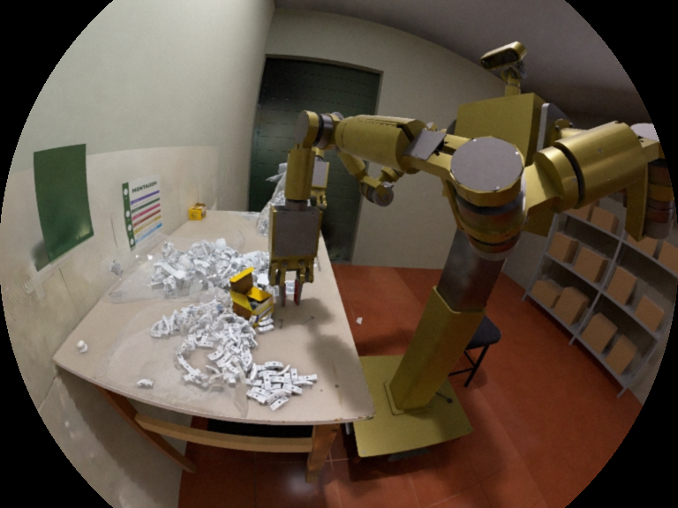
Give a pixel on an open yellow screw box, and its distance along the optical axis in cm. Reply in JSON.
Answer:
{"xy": [244, 288], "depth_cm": 43.9}

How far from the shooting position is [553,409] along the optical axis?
2.895ft

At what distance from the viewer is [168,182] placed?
66.6 centimetres

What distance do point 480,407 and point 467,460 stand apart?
0.396m

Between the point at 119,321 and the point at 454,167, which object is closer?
the point at 454,167

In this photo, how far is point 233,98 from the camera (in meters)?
1.173

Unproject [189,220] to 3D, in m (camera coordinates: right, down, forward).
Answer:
(-0.676, -0.153, 0.903)

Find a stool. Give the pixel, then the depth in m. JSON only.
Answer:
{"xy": [482, 332], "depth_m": 1.020}

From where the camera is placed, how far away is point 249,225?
3.071ft

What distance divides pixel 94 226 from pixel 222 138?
1057 mm

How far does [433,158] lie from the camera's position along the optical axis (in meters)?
0.207

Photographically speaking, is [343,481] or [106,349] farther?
[343,481]

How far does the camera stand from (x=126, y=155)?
401 millimetres

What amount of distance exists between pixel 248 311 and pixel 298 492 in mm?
883

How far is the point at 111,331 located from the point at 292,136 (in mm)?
2162

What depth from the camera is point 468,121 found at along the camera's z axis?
49.8 centimetres

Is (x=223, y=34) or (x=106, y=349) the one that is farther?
(x=223, y=34)

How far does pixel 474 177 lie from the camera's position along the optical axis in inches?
6.74

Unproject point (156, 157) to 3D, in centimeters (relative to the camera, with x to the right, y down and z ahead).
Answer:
(-59.4, -31.5, 55.5)
